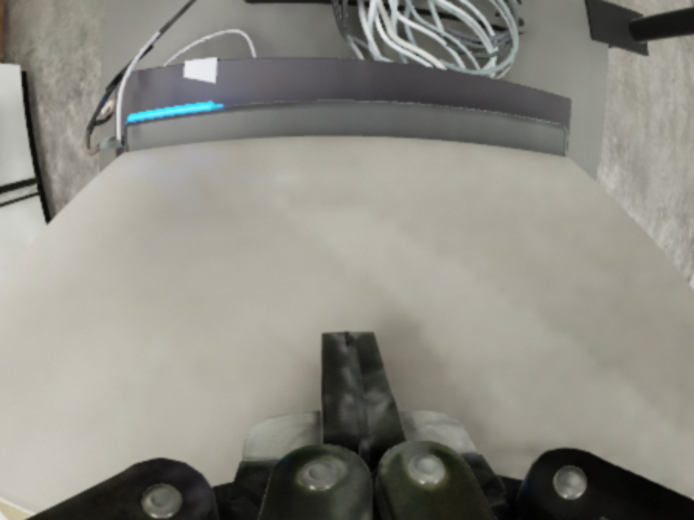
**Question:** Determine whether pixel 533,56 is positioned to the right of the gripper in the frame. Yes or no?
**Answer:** Yes.

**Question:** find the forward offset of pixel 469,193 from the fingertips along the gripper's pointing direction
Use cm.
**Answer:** 10.4 centimetres.

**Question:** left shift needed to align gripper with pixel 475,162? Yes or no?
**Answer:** No.

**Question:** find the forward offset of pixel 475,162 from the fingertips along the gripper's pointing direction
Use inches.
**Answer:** 5.7 inches.

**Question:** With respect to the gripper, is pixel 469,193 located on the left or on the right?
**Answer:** Right.

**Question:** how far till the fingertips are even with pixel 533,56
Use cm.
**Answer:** 30.1 centimetres.

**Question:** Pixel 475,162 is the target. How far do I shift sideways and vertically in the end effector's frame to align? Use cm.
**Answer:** 9.0 centimetres to the right, then 5.0 centimetres up.

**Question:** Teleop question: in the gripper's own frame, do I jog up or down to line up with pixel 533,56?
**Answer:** Up.

